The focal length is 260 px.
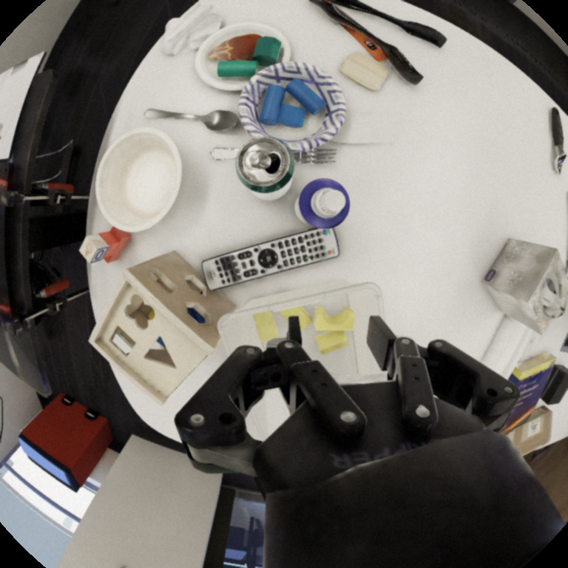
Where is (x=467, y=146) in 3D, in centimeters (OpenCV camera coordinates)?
(33.0, -24.7, 32.7)

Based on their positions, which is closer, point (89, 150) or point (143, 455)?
point (89, 150)

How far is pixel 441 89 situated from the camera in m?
0.30

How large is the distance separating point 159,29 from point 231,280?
1605mm

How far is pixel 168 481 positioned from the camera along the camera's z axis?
3.759ft

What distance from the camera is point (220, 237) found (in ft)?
1.25

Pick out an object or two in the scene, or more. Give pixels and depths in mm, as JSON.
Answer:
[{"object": "green octagonal block", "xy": [271, 44], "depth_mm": 259}, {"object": "grey tissue box", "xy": [521, 288], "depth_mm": 291}, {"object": "red box", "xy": [65, 471], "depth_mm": 884}, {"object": "remote", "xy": [228, 271], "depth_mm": 375}, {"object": "green soda can", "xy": [264, 155], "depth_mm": 239}, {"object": "wooden shape sorter box", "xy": [166, 279], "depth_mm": 311}]

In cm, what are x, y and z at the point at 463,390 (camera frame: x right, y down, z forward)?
(9.0, 5.3, 9.9)

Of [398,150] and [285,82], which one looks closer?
[285,82]

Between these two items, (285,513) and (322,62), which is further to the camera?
(322,62)

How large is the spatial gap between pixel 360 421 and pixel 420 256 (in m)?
0.39

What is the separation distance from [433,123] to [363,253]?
0.870ft

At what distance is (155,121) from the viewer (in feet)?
1.08

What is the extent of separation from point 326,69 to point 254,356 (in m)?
0.43

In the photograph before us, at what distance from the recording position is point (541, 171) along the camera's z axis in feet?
1.06

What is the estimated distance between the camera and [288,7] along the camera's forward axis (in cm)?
26.3

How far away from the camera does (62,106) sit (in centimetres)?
88.8

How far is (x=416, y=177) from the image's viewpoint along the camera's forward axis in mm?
350
